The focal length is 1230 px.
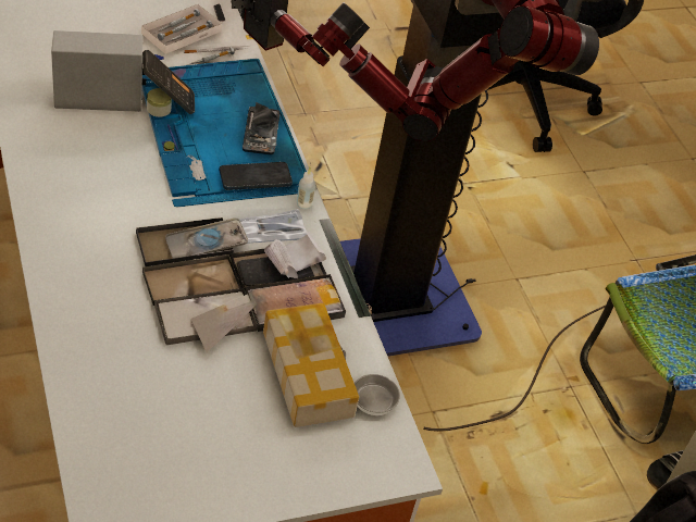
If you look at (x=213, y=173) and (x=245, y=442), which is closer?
(x=245, y=442)

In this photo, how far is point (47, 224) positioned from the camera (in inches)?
97.11

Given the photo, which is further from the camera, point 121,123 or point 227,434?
point 121,123

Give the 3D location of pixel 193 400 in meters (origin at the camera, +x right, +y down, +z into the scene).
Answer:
(-0.278, 0.251, 2.215)

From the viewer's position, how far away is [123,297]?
236.1 centimetres

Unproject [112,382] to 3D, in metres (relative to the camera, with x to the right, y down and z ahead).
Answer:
(-0.423, 0.218, 2.219)

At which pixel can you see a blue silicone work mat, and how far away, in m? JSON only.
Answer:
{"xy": [238, 78], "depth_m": 2.864}

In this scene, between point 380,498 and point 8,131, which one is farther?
point 8,131

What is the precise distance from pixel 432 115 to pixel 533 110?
1.571m

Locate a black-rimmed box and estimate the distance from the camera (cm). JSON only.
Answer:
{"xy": [332, 315], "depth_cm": 238.2}

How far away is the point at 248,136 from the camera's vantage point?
8.888 ft

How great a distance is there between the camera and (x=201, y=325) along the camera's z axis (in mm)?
2314

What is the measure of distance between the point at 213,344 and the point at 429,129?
2.042ft

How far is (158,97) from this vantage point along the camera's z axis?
270.3 centimetres

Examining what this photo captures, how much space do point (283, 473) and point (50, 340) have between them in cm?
50.5

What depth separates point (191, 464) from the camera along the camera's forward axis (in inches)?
83.49

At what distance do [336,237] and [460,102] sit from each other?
1.234 ft

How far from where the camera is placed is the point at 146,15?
298.8cm

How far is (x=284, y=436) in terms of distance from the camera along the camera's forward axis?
2187mm

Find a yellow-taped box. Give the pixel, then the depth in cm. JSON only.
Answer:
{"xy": [322, 375], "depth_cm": 221.1}

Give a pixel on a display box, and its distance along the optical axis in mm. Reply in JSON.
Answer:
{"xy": [179, 276], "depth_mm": 2414}
